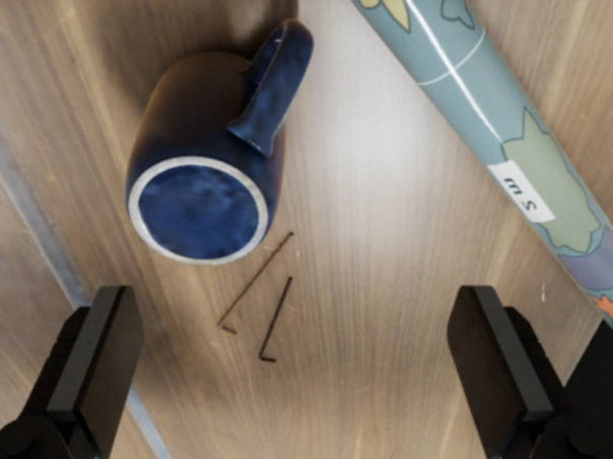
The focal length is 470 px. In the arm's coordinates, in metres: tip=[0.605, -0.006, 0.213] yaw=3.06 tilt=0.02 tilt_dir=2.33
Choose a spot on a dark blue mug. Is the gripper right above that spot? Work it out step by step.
Dark blue mug: pixel (221, 118)
Spot straight below the gripper: (284, 60)
Error right in the picture ≈ -0.030 m
Error up in the picture ≈ 0.001 m
Picture right, in the arm's axes = (cos(yaw), sin(yaw)) = (cos(3.06), sin(3.06)) = (-0.997, 0.082)
Picture up, in the arm's axes = (-sin(yaw), cos(yaw)) = (-0.082, -0.997)
Move = error right × picture right + error up × picture up = -0.030 × (-0.997, 0.082) + 0.001 × (-0.082, -0.997) = (0.030, -0.003) m
Target = tip + move = (0.605, -0.006) + (0.030, -0.003) = (0.635, -0.009) m
Distance to move = √(0.030² + (-0.003)²) = 0.030 m
Lined up (within 0.02 m)? 0.030 ≥ 0.02, so no
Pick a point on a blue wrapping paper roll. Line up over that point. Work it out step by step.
Blue wrapping paper roll: pixel (495, 125)
Spot straight below the gripper: (284, 60)
Error right in the picture ≈ 0.117 m
Error up in the picture ≈ -0.024 m
Picture right, in the arm's axes = (cos(yaw), sin(yaw)) = (cos(3.06), sin(3.06)) = (-0.997, 0.082)
Picture up, in the arm's axes = (-sin(yaw), cos(yaw)) = (-0.082, -0.997)
Move = error right × picture right + error up × picture up = 0.117 × (-0.997, 0.082) + (-0.024) × (-0.082, -0.997) = (-0.115, 0.034) m
Target = tip + move = (0.605, -0.006) + (-0.115, 0.034) = (0.490, 0.028) m
Distance to move = √((-0.115)² + 0.034²) = 0.120 m
Lined up before the move (within 0.02 m)? 0.120 ≥ 0.02, so no
